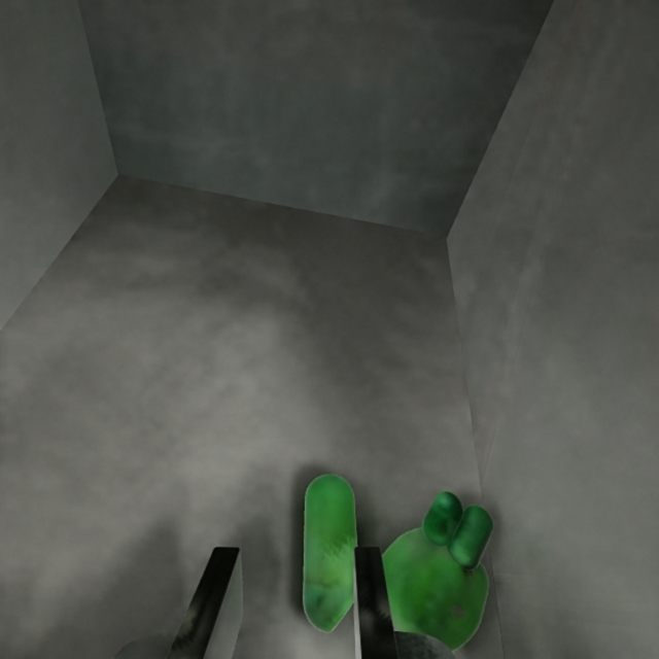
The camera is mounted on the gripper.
So which is further, the toy cucumber near (330, 524) or pixel (380, 221)? -> Pixel (380, 221).
Give me the range from the camera to pixel (45, 270). [millimetres] -> 241 mm.
Figure out whether pixel (205, 638) or pixel (135, 534) is nearer the camera. -> Pixel (205, 638).
which is nearer, pixel (424, 568) or pixel (503, 557) -> Pixel (424, 568).
distance pixel (205, 638) and the toy cucumber near (330, 524)
[millimetres] -> 79 mm.
How far does pixel (483, 71) lie from the point of view of this shot, in millimetres? -> 239 mm.
